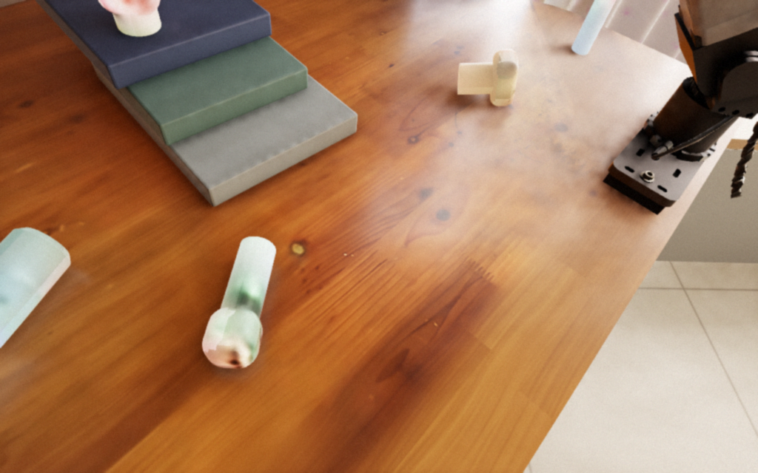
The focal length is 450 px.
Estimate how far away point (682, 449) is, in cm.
105.6
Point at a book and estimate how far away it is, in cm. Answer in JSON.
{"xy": [278, 131], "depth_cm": 43.3}
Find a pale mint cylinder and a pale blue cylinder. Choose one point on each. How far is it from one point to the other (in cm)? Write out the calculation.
Pale mint cylinder: at (227, 350), depth ≈ 29.3 cm
Pale blue cylinder: at (596, 18), depth ≈ 58.7 cm
Difference across the image ≈ 52.9 cm
Depth difference = 58.7 − 29.3 = 29.4 cm
Distance = √(difference across the image² + depth difference²) = √(52.9² + 29.4²) = 60.5 cm
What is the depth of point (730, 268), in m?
1.403
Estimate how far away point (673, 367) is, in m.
1.180
